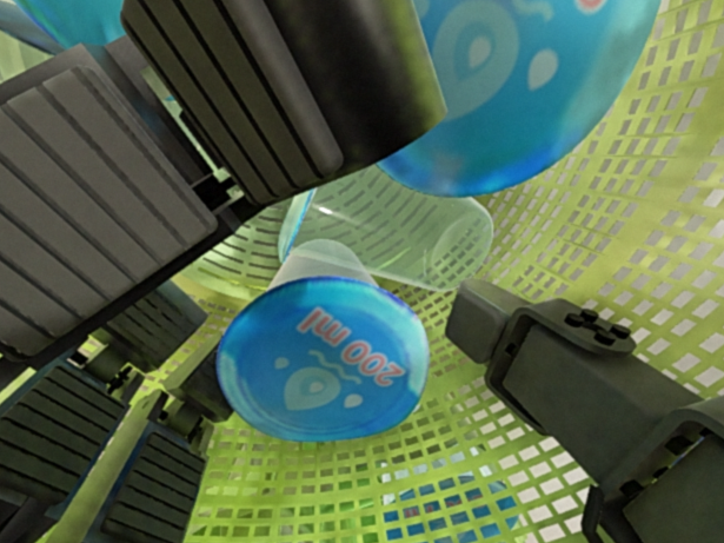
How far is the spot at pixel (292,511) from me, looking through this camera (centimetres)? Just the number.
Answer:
17.3
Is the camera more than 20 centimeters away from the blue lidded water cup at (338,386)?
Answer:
No.
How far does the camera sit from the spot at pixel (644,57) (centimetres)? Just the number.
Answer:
10.6
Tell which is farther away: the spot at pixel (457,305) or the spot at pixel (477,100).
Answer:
spot at pixel (457,305)
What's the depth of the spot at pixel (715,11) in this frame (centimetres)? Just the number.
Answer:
9.0
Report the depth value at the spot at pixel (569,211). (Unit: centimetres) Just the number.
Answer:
12.5
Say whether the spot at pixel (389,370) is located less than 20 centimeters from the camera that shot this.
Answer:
Yes.
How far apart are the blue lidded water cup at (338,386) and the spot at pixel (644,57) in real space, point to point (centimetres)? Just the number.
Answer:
14.9
